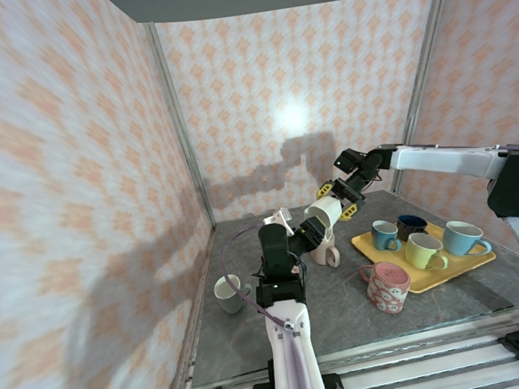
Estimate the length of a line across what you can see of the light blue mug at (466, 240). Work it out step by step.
Actual size ≈ 11.3 cm
Endpoints: (466, 222), (466, 255)
Size in pixels = 255 - 222 = 33 px
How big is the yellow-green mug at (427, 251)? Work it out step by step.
Actual size ≈ 11.6 cm
Endpoints: (427, 234), (427, 269)
Size in pixels = 269 - 234 = 35 px
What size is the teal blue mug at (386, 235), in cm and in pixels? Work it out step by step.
Actual size ≈ 11.3 cm
Endpoints: (386, 221), (386, 250)
Size in pixels = 250 - 221 = 29 px
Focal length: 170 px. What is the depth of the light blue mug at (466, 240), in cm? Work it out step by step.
Distance = focal length × actual size / size in pixels = 170 × 11.3 / 33 = 58.2 cm
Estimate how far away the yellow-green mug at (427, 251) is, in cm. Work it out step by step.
Distance = focal length × actual size / size in pixels = 170 × 11.6 / 35 = 56.3 cm
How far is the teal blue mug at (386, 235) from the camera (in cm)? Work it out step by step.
Distance = focal length × actual size / size in pixels = 170 × 11.3 / 29 = 66.2 cm
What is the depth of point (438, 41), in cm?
74.7
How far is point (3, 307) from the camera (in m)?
0.191
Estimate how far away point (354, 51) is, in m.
0.756
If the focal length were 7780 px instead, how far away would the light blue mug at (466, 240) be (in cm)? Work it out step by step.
Distance = focal length × actual size / size in pixels = 7780 × 11.3 / 33 = 2664.1 cm
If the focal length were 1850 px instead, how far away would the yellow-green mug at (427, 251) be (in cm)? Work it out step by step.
Distance = focal length × actual size / size in pixels = 1850 × 11.6 / 35 = 613.1 cm
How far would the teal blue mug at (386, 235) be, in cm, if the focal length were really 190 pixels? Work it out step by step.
Distance = focal length × actual size / size in pixels = 190 × 11.3 / 29 = 74.0 cm
